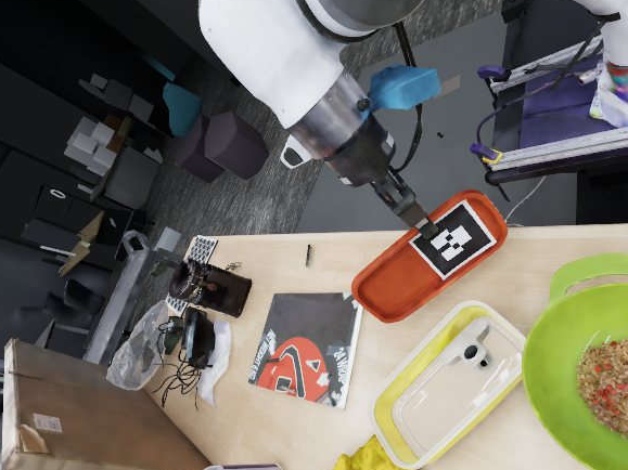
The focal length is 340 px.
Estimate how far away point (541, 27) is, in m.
0.885
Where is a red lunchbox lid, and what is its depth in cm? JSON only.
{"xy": [397, 288], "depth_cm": 52.1}
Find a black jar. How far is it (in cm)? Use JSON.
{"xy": [226, 300], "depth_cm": 91.0}
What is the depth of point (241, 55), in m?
0.300
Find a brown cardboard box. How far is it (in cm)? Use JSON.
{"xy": [52, 401], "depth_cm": 73.5}
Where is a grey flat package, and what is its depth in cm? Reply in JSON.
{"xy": [319, 339], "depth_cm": 70.4}
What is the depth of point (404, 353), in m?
0.571
